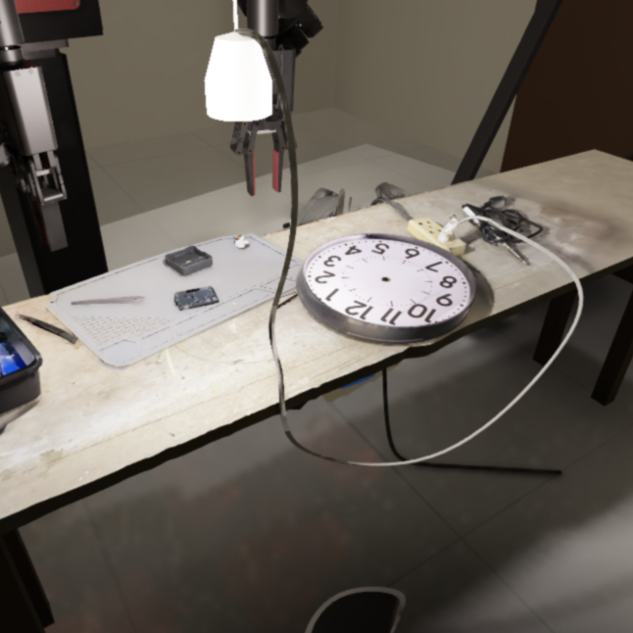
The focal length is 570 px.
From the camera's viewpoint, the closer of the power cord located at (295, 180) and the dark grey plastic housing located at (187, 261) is the power cord.
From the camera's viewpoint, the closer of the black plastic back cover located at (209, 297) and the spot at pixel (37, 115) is the spot at pixel (37, 115).
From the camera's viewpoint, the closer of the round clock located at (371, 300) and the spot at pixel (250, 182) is the round clock located at (371, 300).
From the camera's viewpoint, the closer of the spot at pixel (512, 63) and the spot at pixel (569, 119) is the spot at pixel (512, 63).
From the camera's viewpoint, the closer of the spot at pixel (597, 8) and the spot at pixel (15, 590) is the spot at pixel (15, 590).
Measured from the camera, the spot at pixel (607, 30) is 1.775 m away.
